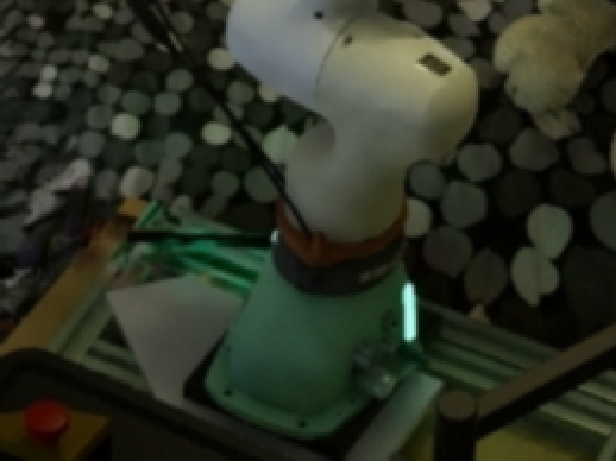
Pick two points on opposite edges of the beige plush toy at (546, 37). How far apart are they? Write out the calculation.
Real size ≈ 8.8 cm
Opposite edges: (523, 17), (587, 73)
Size in pixels = √((587 − 523)² + (73 − 17)²) = 85 px
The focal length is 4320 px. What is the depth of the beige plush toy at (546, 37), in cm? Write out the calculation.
Distance = focal length × real size ÷ size in pixels = 4320 × 8.8 ÷ 85 = 447.2 cm
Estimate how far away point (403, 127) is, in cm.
387.9
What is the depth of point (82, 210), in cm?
425.5
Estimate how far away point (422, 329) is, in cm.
415.5
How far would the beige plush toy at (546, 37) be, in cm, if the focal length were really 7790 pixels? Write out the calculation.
Distance = focal length × real size ÷ size in pixels = 7790 × 8.8 ÷ 85 = 806.5 cm
